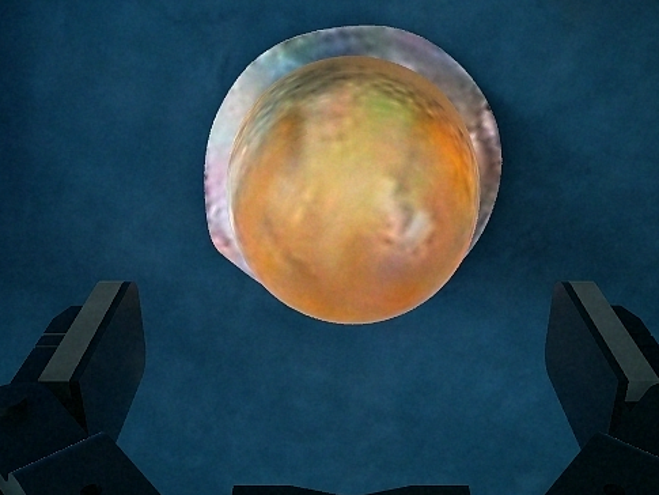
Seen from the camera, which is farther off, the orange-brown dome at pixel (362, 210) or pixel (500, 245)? Pixel (500, 245).
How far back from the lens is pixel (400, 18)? 21.2 cm.
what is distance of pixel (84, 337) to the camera 12.9 cm.
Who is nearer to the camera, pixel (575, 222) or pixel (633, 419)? Pixel (633, 419).
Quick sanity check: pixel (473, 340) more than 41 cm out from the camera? No.
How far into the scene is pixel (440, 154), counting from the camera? 18.9 cm.
